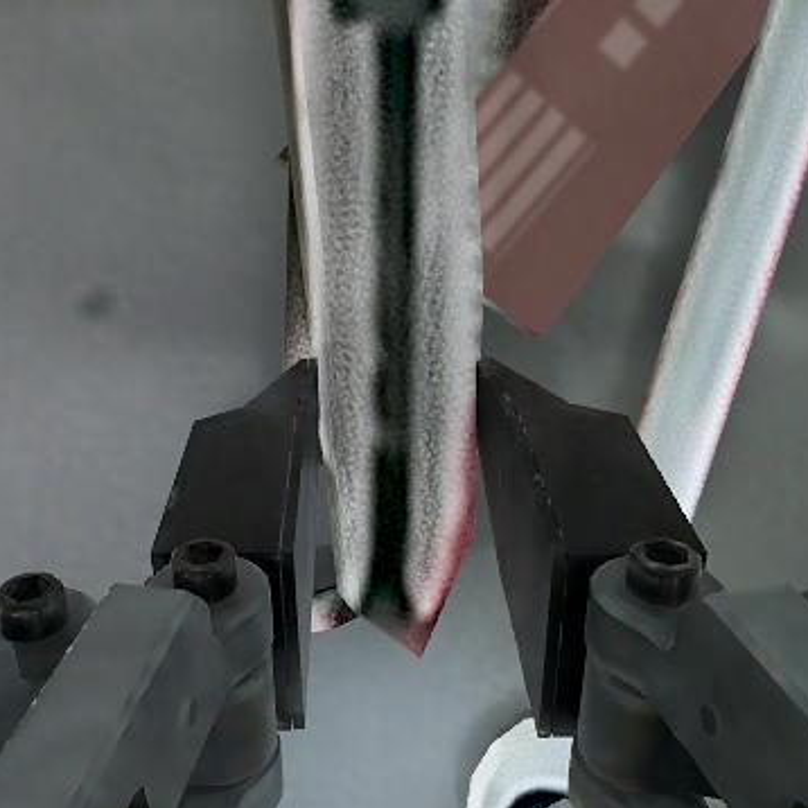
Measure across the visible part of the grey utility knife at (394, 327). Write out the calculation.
Real size ≈ 2.3 cm
Opposite edges: (309, 331), (480, 323)
Size in pixels = √((480 - 309)² + (331 - 323)²) = 171 px
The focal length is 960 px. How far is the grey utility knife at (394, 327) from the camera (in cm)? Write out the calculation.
Depth = focal length × real size / size in pixels = 960 × 2.3 / 171 = 12.9 cm
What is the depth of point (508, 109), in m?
0.14
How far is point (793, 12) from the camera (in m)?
0.14
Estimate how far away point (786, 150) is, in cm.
14.7
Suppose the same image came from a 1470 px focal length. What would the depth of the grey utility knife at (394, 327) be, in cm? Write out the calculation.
Depth = focal length × real size / size in pixels = 1470 × 2.3 / 171 = 19.8 cm
